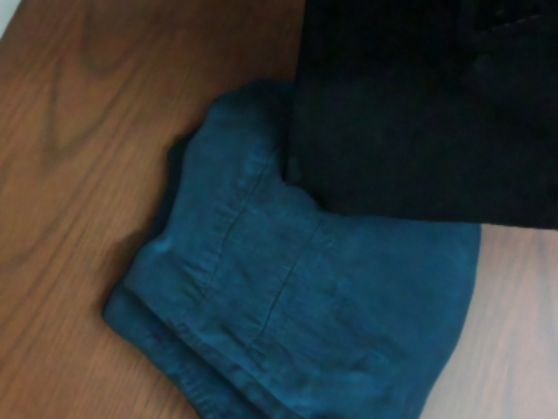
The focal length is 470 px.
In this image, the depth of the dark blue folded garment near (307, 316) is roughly fourteen inches.
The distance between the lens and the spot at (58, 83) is seventeen inches.
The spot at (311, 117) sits twelve inches from the camera.
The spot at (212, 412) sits thirteen inches from the camera.
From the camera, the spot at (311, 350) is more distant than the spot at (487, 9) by four inches.
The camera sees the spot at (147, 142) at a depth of seventeen inches.
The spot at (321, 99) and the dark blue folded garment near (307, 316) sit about six inches from each other.
